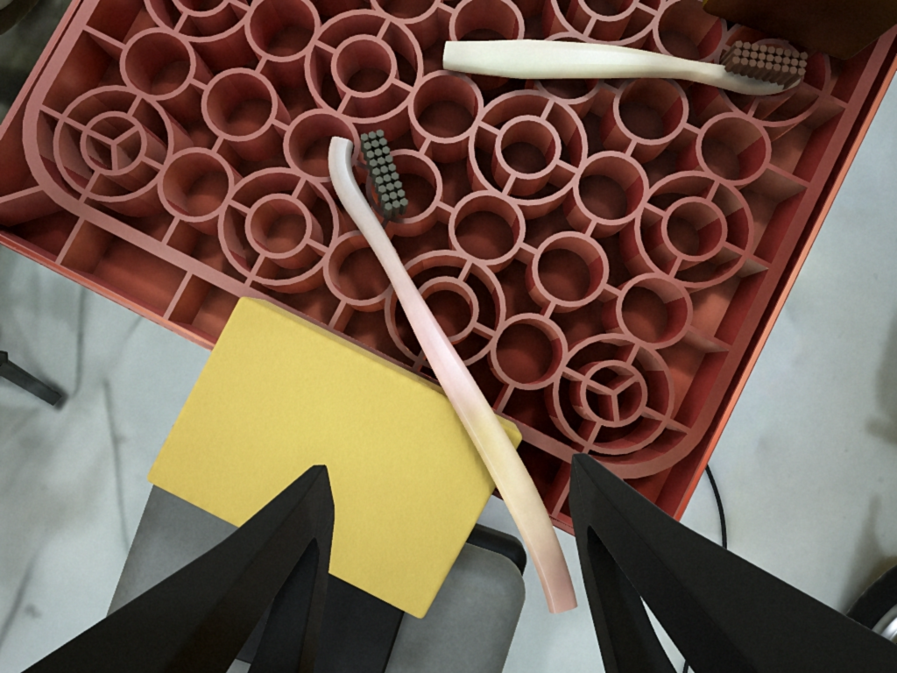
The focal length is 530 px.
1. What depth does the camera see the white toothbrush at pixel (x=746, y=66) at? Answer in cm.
About 19.6cm.
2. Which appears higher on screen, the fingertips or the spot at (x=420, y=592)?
The fingertips.
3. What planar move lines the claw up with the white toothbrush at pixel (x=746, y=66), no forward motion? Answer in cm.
Right: 11.2cm and up: 7.9cm.
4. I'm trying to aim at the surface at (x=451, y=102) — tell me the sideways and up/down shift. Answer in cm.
Right: 0.3cm and up: 6.5cm.
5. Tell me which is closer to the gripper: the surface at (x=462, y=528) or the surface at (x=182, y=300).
The surface at (x=462, y=528).
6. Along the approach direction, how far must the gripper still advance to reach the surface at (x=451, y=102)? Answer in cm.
About 16.1cm.
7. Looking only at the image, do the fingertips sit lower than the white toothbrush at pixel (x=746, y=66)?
Yes.
